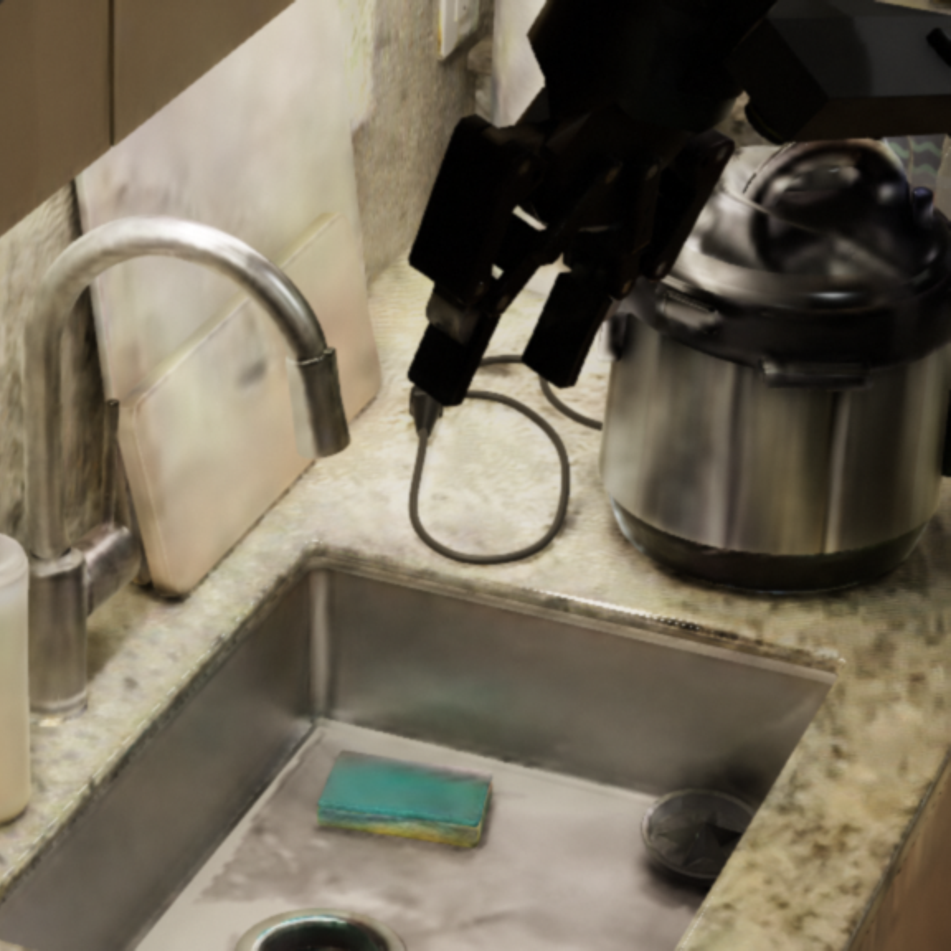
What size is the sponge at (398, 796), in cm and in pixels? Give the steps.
Real size ~ 11.3 cm
Endpoints: (325, 786), (487, 810)
Size in pixels = sqrt((487 - 325)**2 + (810 - 786)**2) = 164 px
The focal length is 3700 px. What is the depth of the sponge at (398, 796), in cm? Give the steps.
Depth = focal length * real size / size in pixels = 3700 * 11.3 / 164 = 254.9 cm
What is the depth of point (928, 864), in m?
2.548
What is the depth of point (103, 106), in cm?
172.3
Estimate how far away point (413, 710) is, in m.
2.628
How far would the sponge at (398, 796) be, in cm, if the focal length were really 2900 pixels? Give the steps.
Depth = focal length * real size / size in pixels = 2900 * 11.3 / 164 = 199.8 cm
